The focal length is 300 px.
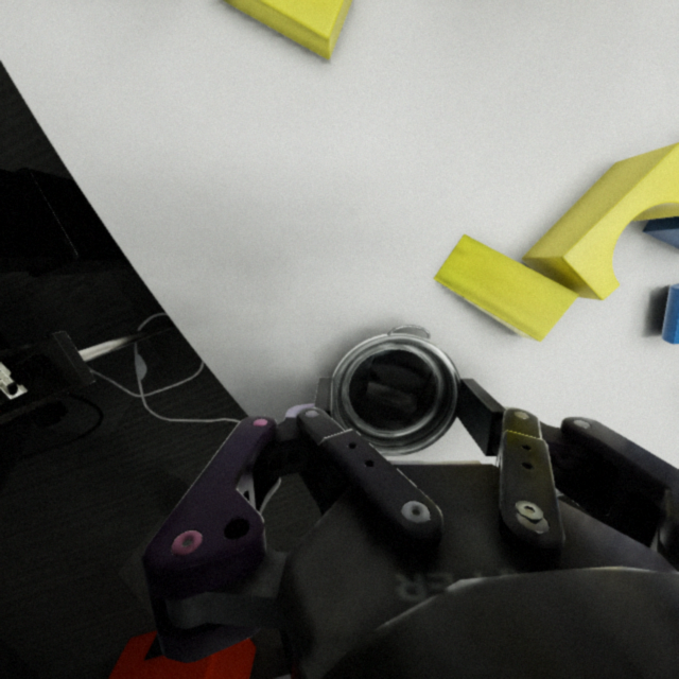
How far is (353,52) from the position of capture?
13.9 centimetres

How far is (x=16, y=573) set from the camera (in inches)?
47.31

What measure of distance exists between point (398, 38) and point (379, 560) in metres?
0.20

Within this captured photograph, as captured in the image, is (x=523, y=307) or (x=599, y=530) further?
(x=523, y=307)

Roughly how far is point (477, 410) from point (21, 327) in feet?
4.33

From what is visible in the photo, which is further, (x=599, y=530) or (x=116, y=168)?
(x=116, y=168)

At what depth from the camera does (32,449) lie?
1.05 metres

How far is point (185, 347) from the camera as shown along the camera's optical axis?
94.7 centimetres

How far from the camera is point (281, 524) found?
3.694 ft

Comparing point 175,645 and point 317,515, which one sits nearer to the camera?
point 175,645

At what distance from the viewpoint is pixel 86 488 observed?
3.579 feet

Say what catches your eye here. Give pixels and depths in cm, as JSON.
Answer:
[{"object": "yellow block", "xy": [480, 283], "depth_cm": 15.7}]

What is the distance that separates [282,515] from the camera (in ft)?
3.66

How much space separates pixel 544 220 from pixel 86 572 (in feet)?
5.96

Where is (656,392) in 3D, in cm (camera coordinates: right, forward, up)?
(19.2, 18.2, -3.2)

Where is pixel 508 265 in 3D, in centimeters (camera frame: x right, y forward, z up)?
(8.5, 15.2, 3.7)

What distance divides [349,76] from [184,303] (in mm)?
142

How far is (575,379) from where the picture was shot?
0.18m
